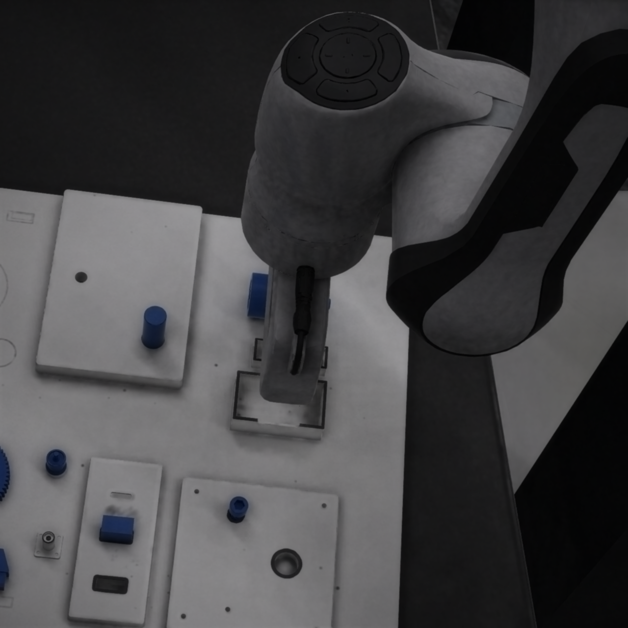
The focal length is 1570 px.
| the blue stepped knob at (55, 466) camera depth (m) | 1.1 |
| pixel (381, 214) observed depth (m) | 1.2 |
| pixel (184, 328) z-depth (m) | 1.2 |
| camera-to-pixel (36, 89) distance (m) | 1.3 |
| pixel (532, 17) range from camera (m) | 1.5 |
